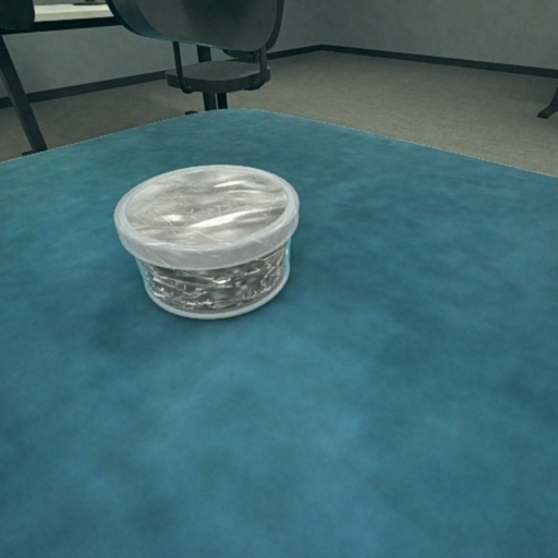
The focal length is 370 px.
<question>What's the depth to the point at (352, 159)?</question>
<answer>roughly 0.232 m</answer>
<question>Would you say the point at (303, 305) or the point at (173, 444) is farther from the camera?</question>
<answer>the point at (303, 305)</answer>
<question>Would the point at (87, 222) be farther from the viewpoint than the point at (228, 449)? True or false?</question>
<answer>true</answer>
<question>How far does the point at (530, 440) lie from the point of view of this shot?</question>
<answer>roughly 0.090 m</answer>
